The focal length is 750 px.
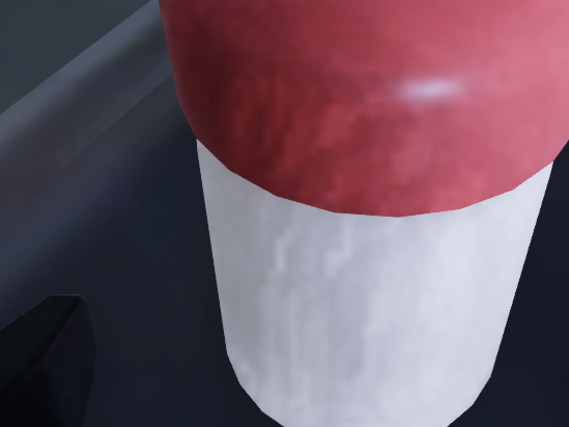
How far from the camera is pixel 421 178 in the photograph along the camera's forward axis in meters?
0.061

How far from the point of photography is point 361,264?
72 mm

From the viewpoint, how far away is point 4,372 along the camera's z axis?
0.246 feet

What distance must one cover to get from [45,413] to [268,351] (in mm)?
26

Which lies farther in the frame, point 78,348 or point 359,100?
point 78,348

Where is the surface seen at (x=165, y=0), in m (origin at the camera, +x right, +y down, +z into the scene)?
(-0.010, -0.018, 0.065)

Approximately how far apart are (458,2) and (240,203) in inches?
1.17

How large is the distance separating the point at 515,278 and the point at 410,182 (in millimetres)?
33

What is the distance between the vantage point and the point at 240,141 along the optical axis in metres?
0.064

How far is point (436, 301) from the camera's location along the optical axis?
7.7 cm

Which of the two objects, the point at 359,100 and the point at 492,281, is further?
the point at 492,281

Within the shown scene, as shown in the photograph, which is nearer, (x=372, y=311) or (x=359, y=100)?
(x=359, y=100)

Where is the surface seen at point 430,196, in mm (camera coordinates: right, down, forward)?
(12, -1, 63)

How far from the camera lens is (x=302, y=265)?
0.245 feet

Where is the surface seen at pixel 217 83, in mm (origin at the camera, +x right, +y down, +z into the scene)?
(-5, -10, 61)

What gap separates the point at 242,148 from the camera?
0.065m

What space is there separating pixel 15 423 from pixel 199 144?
33 mm

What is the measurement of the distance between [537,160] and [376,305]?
22mm

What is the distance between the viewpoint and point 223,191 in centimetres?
7.6

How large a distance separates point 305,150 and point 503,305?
4.0cm

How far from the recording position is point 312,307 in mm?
79
